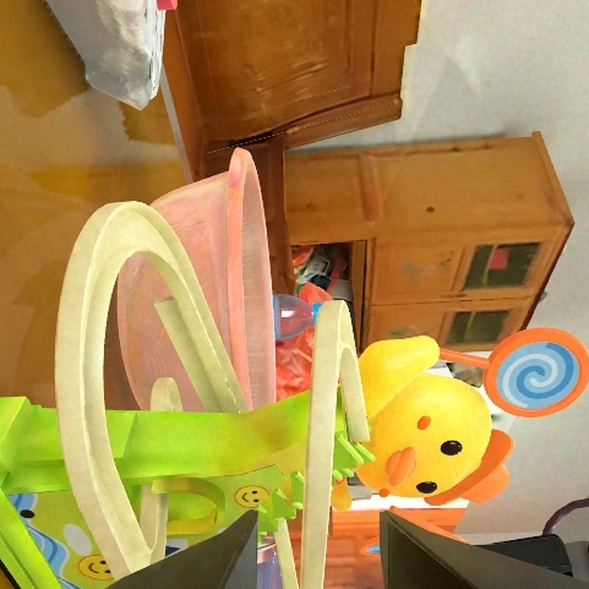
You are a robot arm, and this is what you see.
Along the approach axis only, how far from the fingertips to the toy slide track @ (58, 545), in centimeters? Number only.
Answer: 9.4
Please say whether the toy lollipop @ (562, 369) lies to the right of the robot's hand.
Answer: Yep
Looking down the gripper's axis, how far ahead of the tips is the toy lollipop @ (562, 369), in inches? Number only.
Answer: 3.1
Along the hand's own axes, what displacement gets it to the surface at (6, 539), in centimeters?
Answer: left by 12.7, down by 1.5, forward by 8.9
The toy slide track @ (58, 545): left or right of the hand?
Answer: left
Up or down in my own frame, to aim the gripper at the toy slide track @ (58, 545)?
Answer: down
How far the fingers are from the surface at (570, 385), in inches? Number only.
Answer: 5.7
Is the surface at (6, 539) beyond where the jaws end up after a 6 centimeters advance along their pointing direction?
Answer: Yep
